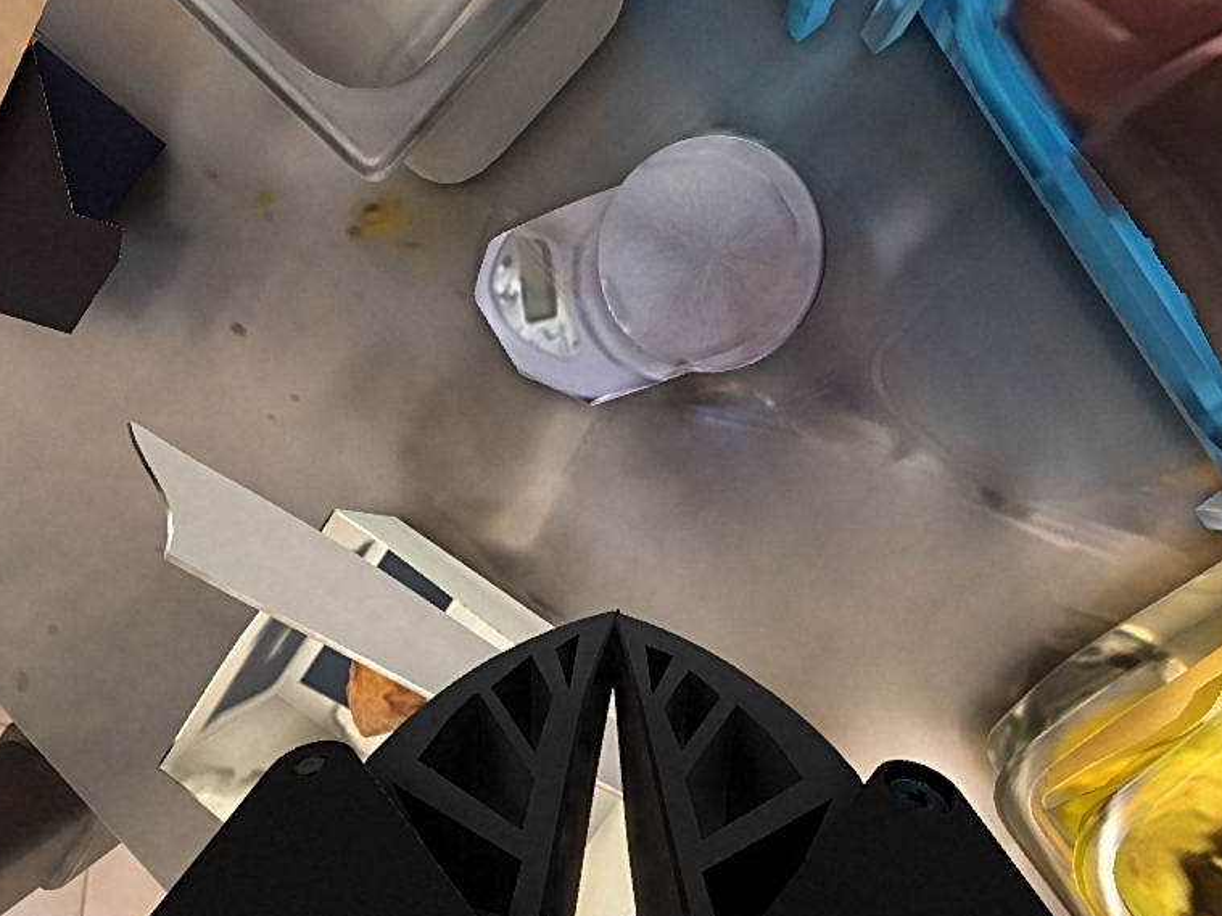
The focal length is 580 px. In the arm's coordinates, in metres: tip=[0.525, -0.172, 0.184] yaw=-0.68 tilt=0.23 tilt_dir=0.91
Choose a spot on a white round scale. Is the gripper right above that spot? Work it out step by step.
White round scale: at (657, 251)
Where the gripper would land: (614, 546)
Gap right in the picture ≈ 0.014 m
Gap up in the picture ≈ 0.129 m
Picture right, in the arm's axes = (cos(yaw), sin(yaw)) = (cos(-0.68), sin(-0.68)) = (0.778, -0.629)
Picture up, in the arm's axes = (-sin(yaw), cos(yaw)) = (0.629, 0.778)
Move = gap right × picture right + gap up × picture up = 0.014 × (0.778, -0.629) + 0.129 × (0.629, 0.778) = (0.092, 0.092) m
Target = tip + move = (0.525, -0.172) + (0.092, 0.092) = (0.617, -0.080) m
Length of the move = √(0.092² + 0.092²) = 0.130 m
Lined up (within 0.02 m)? 0.130 ≥ 0.02, so no
